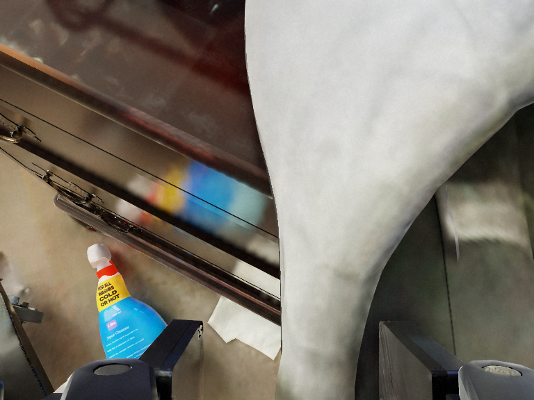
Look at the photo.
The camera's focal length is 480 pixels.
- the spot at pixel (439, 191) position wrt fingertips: right: 1.7 inches, then up: 1.6 inches, then forward: 0.7 inches
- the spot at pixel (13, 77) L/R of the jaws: left
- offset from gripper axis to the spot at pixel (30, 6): left: 3.8 inches, then up: 4.5 inches
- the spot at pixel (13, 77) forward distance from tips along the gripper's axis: 5.3 inches
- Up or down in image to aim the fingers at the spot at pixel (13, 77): up
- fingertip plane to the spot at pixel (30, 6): 2.6 inches
